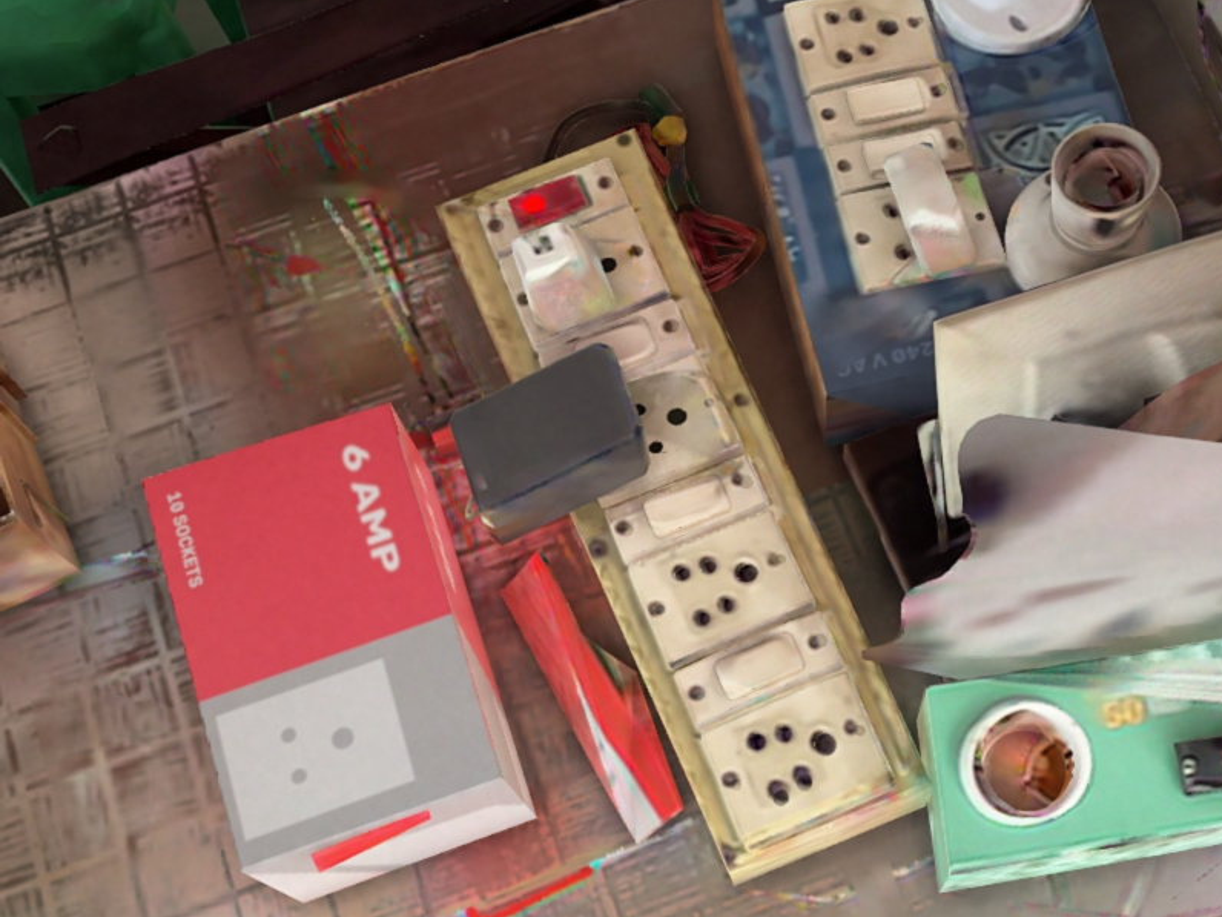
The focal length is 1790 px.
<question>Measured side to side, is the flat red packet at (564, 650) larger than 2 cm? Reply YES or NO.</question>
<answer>YES</answer>
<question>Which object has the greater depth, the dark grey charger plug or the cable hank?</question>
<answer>The cable hank</answer>
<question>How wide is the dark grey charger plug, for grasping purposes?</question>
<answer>6.7 cm</answer>
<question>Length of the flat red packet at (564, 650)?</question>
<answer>11.3 cm</answer>
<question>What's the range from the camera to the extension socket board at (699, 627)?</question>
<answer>66.1 cm</answer>
